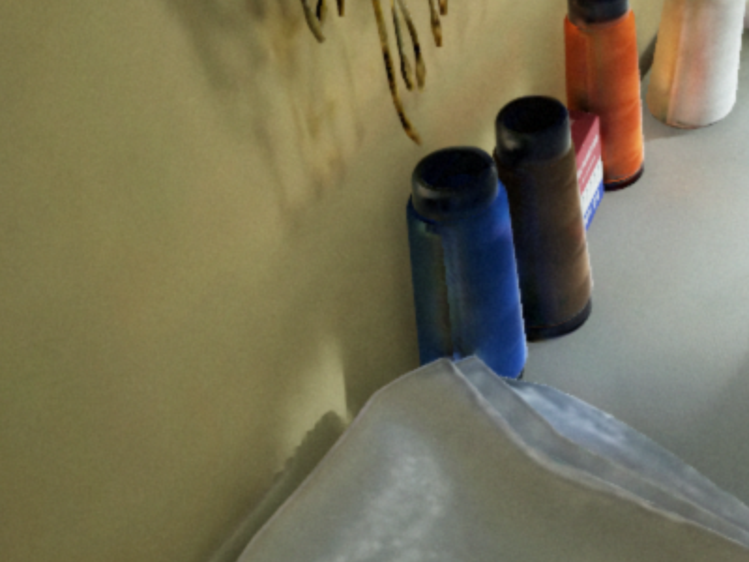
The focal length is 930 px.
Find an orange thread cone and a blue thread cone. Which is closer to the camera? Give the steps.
Orange thread cone: pixel (592, 60), depth ~ 50.1 cm
Blue thread cone: pixel (459, 300), depth ~ 40.8 cm
Comparison: 40.8 < 50.1
Closer: blue thread cone
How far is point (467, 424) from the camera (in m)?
0.386
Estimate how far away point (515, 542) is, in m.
0.348
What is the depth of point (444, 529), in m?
0.354
